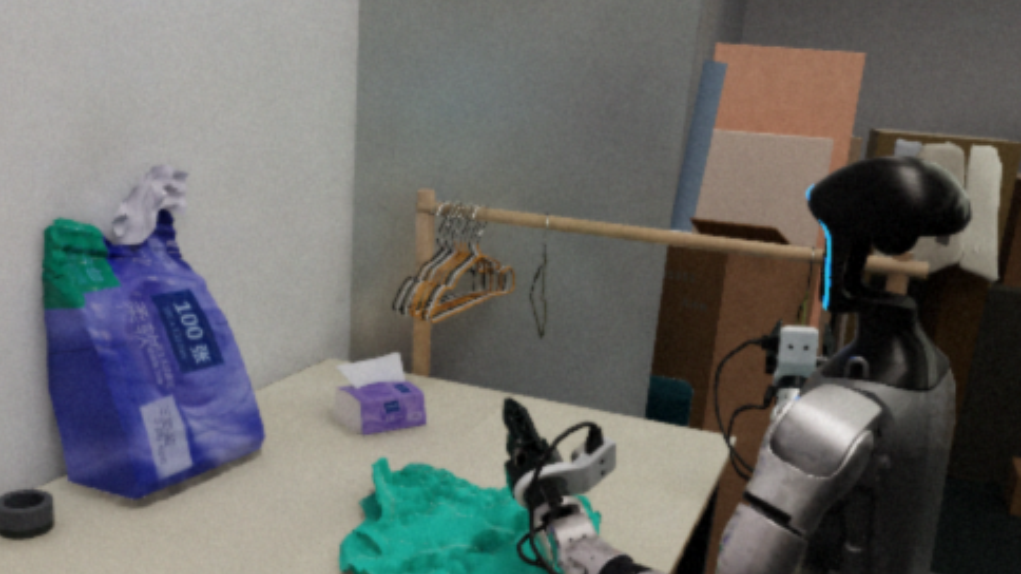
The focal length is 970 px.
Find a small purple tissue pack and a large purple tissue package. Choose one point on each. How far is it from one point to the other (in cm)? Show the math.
Small purple tissue pack: at (376, 378), depth ≈ 157.4 cm
Large purple tissue package: at (159, 387), depth ≈ 125.5 cm
Difference in the image plane ≈ 24.6 cm
Depth difference = 157.4 - 125.5 = 31.9 cm
Distance = √(difference in the image plane² + depth difference²) = √(24.6² + 31.9²) = 40.3 cm
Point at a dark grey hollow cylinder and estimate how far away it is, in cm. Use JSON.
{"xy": [39, 509], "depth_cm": 113.2}
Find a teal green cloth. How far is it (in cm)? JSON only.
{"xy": [454, 564], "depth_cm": 110.7}
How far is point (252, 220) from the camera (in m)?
1.618
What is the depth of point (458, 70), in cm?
192.5
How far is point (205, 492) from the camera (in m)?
1.289
